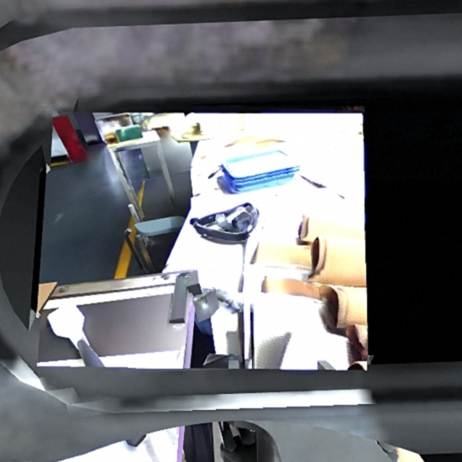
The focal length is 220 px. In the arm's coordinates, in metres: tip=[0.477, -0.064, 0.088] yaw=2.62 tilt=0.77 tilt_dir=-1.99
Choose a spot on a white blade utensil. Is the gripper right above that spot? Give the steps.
White blade utensil: at (73, 320)
Going straight down, the gripper lands at: (273, 413)
Error right in the picture: about -0.277 m
Error up in the picture: about 0.106 m
Picture right, in the arm's axes = (cos(yaw), sin(yaw)) = (cos(2.62), sin(2.62)) = (-0.867, 0.498)
Picture up, in the arm's axes = (-sin(yaw), cos(yaw)) = (-0.498, -0.867)
Move = error right * picture right + error up * picture up = -0.277 * (-0.867, 0.498) + 0.106 * (-0.498, -0.867) = (0.187, -0.230) m
Target = tip + move = (0.477, -0.064) + (0.187, -0.230) = (0.664, -0.294) m
Distance to move = sqrt(0.187^2 + (-0.230)^2) = 0.296 m
Lined up (within 0.02 m)? 0.296 >= 0.02, so no
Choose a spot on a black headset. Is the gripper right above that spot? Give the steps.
Black headset: at (244, 219)
Going straight down, the gripper lands at: (273, 413)
Error right in the picture: about -0.011 m
Error up in the picture: about 0.404 m
Picture right, in the arm's axes = (cos(yaw), sin(yaw)) = (cos(2.62), sin(2.62)) = (-0.867, 0.498)
Picture up, in the arm's axes = (-sin(yaw), cos(yaw)) = (-0.498, -0.867)
Move = error right * picture right + error up * picture up = -0.011 * (-0.867, 0.498) + 0.404 * (-0.498, -0.867) = (-0.192, -0.356) m
Target = tip + move = (0.477, -0.064) + (-0.192, -0.356) = (0.285, -0.420) m
Distance to move = sqrt((-0.192)^2 + (-0.356)^2) = 0.404 m
Lined up (within 0.02 m)? 0.404 >= 0.02, so no
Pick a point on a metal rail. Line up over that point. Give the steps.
Metal rail: at (58, 293)
Going straight down, the gripper lands at: (273, 413)
Error right in the picture: about -0.342 m
Error up in the picture: about 0.166 m
Picture right, in the arm's axes = (cos(yaw), sin(yaw)) = (cos(2.62), sin(2.62)) = (-0.867, 0.498)
Picture up, in the arm's axes = (-sin(yaw), cos(yaw)) = (-0.498, -0.867)
Move = error right * picture right + error up * picture up = -0.342 * (-0.867, 0.498) + 0.166 * (-0.498, -0.867) = (0.214, -0.314) m
Target = tip + move = (0.477, -0.064) + (0.214, -0.314) = (0.691, -0.378) m
Distance to move = sqrt(0.214^2 + (-0.314)^2) = 0.380 m
Lined up before moving (within 0.02 m)? 0.380 >= 0.02, so no
